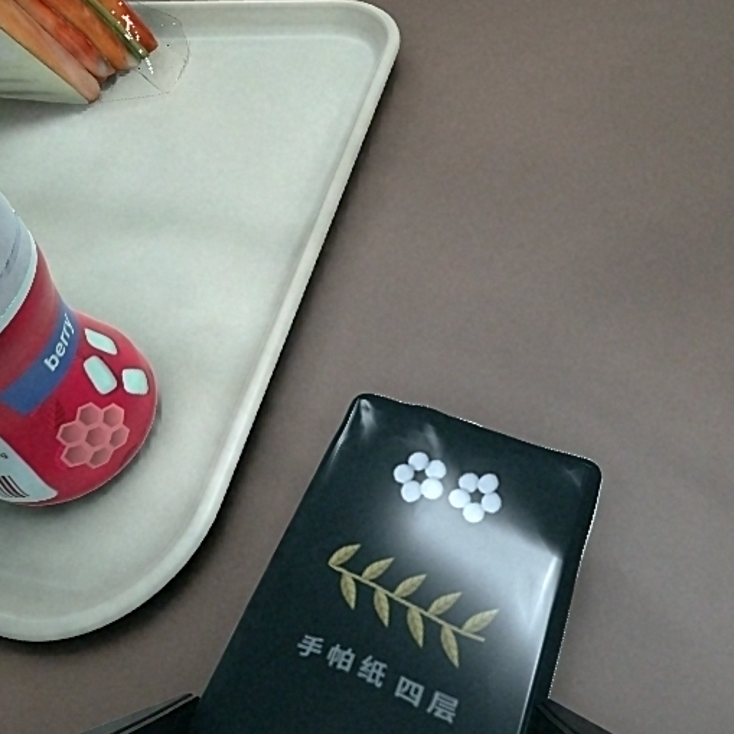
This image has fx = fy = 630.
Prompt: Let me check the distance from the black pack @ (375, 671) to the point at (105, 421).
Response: 9.6 cm

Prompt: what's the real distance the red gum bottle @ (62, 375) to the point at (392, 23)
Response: 19.6 cm

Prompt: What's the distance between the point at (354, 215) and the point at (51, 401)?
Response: 11.4 cm

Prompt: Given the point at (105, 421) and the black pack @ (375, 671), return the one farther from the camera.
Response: the point at (105, 421)

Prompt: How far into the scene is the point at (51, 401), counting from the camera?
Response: 15.3 cm

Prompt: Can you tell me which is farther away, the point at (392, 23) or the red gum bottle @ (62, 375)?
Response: the point at (392, 23)

